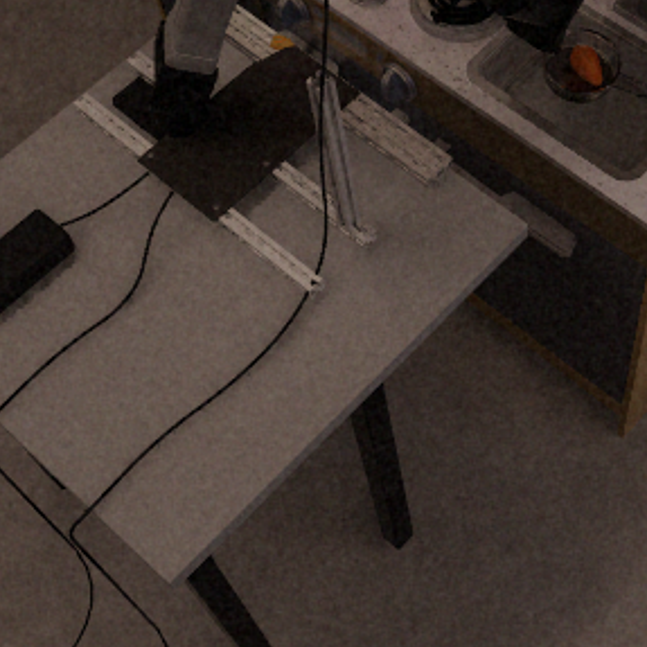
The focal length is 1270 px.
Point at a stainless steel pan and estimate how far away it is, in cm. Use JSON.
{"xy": [575, 86], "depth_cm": 155.9}
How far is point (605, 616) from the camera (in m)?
1.859
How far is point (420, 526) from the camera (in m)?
1.930
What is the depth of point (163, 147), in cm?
149.1
